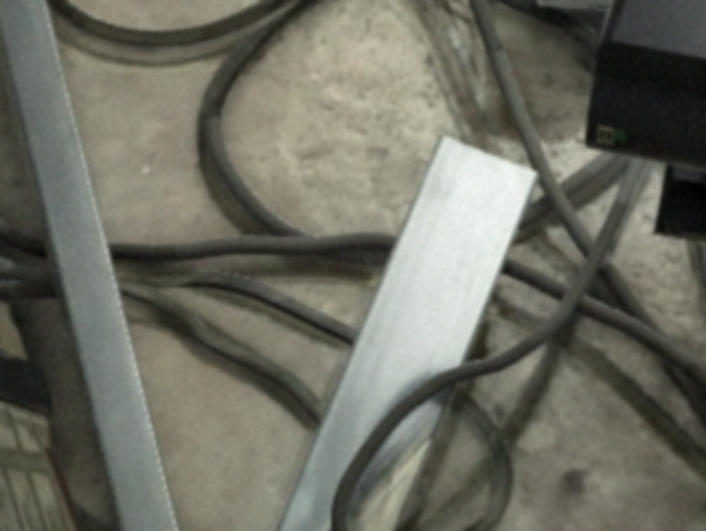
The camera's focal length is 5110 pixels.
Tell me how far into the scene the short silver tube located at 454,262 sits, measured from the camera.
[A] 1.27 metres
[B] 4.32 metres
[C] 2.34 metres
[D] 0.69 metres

[C] 2.34 metres

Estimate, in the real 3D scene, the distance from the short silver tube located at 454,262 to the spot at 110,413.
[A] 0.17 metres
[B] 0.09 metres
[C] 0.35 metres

[A] 0.17 metres

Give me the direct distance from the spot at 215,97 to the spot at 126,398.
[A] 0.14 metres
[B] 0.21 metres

[B] 0.21 metres

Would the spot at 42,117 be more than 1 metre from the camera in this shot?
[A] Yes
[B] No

[A] Yes

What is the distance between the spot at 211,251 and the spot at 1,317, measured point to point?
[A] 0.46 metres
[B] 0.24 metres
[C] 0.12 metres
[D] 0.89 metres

[C] 0.12 metres

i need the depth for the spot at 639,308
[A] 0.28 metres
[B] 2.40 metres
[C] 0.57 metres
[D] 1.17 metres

[B] 2.40 metres

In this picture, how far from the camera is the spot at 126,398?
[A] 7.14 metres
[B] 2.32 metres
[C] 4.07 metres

[B] 2.32 metres

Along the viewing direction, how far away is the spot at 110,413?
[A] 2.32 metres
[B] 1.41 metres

[A] 2.32 metres

